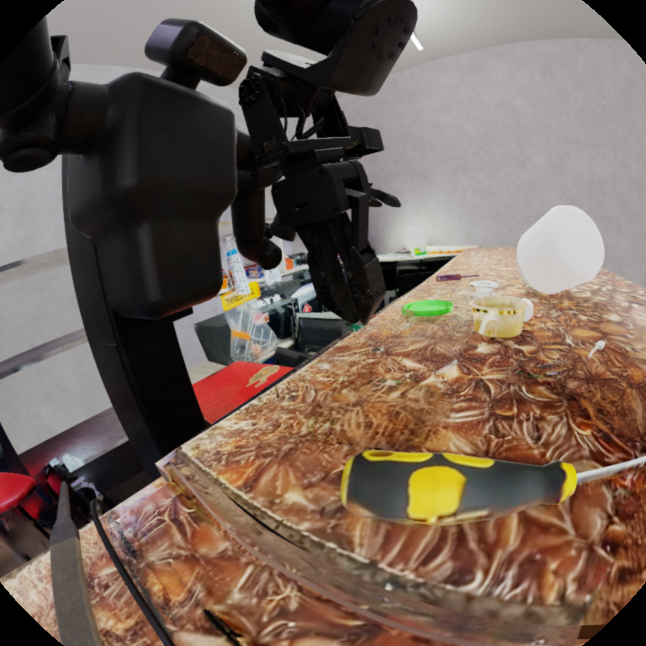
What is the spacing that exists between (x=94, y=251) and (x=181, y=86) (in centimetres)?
28.6

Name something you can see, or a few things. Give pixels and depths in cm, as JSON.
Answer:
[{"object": "green round lid", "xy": [436, 306], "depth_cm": 41.9}, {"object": "grey flat metal file", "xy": [65, 505], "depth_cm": 11.9}, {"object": "white round lamp", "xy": [568, 252], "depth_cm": 29.0}, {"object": "black cord", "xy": [98, 526], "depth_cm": 10.7}]

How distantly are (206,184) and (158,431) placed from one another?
47.4 centimetres

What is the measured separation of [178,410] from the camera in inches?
21.42

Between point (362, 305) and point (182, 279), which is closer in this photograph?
point (362, 305)

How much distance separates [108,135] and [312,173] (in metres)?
0.267

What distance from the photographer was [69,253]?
0.428 m

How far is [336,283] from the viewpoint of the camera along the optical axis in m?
0.307

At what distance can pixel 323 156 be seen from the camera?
222 mm

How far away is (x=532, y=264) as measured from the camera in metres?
0.368

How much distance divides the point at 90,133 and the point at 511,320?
1.751ft

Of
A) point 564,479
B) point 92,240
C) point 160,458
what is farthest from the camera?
point 160,458

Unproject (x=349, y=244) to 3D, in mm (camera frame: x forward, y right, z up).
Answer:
(268, 26, 76)

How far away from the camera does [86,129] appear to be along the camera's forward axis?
0.195m

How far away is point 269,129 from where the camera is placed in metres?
0.196

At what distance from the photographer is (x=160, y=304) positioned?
343 millimetres

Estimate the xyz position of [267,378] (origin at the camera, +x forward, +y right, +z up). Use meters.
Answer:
(1.014, -0.204, -0.204)

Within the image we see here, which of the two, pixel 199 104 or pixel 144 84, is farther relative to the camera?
pixel 199 104
